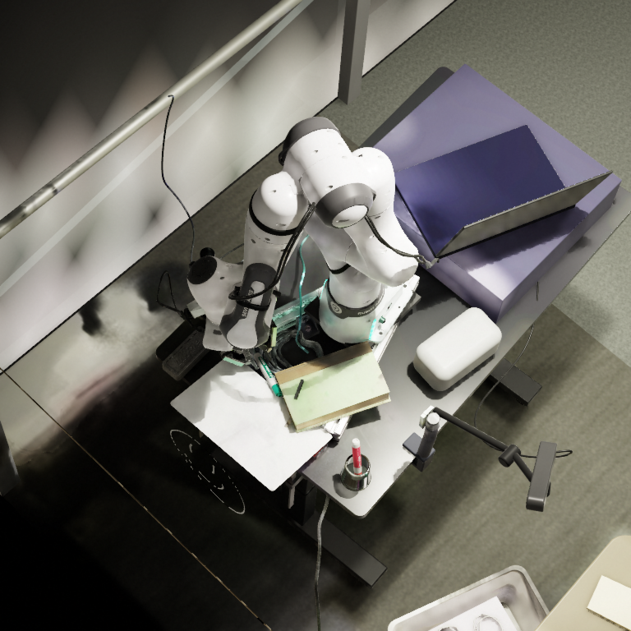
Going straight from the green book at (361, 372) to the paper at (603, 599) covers 0.7 m.
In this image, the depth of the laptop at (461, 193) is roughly 3.5 m.
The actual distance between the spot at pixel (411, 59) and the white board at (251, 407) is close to 2.1 m.
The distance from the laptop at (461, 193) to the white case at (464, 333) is 0.3 m.
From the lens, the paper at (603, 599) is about 3.4 m away.
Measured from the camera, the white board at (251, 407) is 3.3 m away.
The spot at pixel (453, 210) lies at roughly 3.4 m from the camera.
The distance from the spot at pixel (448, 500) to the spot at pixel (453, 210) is 1.1 m.
